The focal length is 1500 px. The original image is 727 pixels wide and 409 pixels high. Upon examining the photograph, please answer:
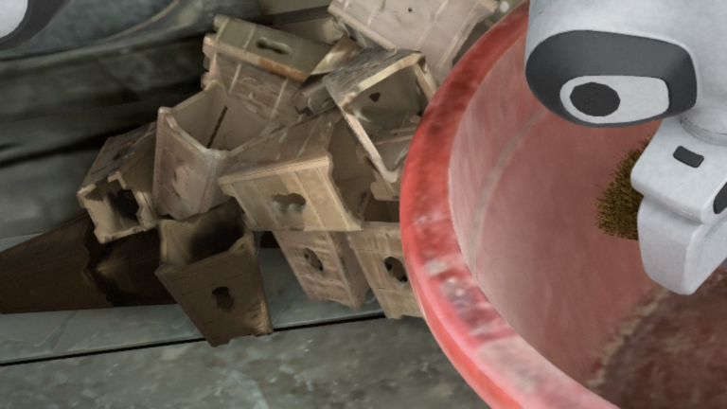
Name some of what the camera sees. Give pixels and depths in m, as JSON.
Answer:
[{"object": "block", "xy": [200, 272], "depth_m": 1.401}, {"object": "brush", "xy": [628, 206], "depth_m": 1.166}]

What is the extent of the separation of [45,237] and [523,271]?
1.938 feet

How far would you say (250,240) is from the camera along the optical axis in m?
1.392

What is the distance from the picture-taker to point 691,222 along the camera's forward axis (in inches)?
39.66

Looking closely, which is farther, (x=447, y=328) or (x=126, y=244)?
(x=126, y=244)

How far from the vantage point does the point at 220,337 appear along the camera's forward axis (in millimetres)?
1465

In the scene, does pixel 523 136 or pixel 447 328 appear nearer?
pixel 447 328

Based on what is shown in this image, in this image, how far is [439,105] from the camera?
1163 millimetres

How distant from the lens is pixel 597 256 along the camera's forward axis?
1338mm

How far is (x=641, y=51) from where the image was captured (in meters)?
0.937

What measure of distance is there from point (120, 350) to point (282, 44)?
349 millimetres

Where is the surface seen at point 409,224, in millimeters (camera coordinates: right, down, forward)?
(32, 14, 1046)

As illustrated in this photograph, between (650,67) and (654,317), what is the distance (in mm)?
475

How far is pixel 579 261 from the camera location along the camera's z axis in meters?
1.317

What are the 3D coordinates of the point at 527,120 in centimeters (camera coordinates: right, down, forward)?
(13.8, -7.0, 125.6)

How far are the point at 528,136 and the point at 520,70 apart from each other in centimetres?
5.8

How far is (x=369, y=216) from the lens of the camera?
142.3cm

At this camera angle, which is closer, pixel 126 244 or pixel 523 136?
pixel 523 136
